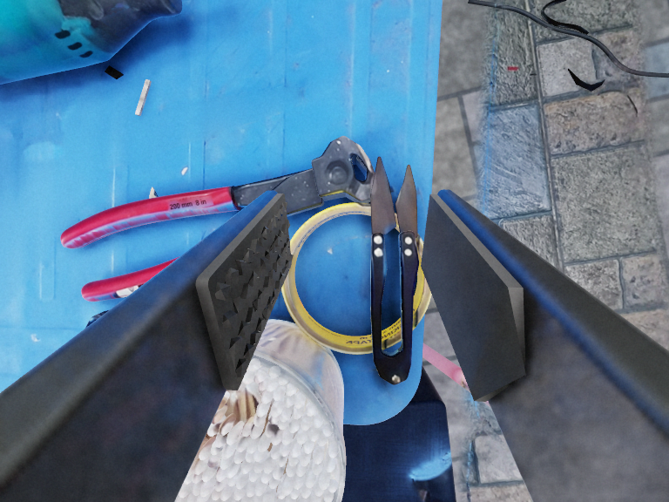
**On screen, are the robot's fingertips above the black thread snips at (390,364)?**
Yes.

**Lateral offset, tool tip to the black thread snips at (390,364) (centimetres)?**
Right by 2.2 centimetres.

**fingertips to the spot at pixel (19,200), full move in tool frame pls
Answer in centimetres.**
Left by 23.1 centimetres; down by 2.2 centimetres; forward by 8.9 centimetres.

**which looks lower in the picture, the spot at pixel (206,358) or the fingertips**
The spot at pixel (206,358).

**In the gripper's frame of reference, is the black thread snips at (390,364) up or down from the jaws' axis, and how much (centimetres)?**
Down by 9.0 centimetres.

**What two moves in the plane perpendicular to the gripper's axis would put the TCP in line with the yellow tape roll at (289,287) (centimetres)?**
Left by 3.7 centimetres; down by 5.9 centimetres.

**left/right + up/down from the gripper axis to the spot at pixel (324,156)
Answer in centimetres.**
Left by 1.8 centimetres; up by 1.1 centimetres.

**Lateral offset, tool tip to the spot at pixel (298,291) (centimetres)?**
Left by 3.5 centimetres.

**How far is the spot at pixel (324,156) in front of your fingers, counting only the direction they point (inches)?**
3.1 inches.

